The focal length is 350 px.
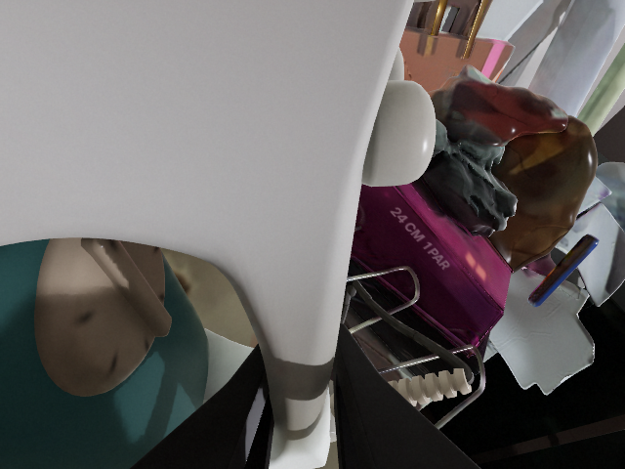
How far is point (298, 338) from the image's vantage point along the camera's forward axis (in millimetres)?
60

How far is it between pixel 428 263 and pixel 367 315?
0.155 meters

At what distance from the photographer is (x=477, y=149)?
40.0cm

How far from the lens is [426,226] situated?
1.257ft

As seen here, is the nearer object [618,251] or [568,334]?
[568,334]

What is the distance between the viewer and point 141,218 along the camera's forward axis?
0.039 metres

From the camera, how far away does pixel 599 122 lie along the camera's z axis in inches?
26.09

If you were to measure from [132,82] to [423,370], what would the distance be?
52.4 cm

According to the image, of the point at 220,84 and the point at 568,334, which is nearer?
the point at 220,84

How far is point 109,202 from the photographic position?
37 mm

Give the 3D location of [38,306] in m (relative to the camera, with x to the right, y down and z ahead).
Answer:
(-0.045, 0.012, 0.058)

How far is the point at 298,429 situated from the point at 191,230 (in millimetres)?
74

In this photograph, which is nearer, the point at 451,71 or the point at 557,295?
the point at 451,71

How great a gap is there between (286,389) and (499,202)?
0.392 meters

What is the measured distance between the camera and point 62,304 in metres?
0.060

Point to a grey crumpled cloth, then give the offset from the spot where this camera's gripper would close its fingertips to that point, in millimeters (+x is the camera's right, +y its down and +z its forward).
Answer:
[451,166], offset (159, -112, 281)

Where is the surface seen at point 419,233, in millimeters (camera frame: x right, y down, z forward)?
(119, -2, 391)

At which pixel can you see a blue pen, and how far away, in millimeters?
(582, 253), 441 millimeters

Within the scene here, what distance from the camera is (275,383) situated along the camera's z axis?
0.075 m
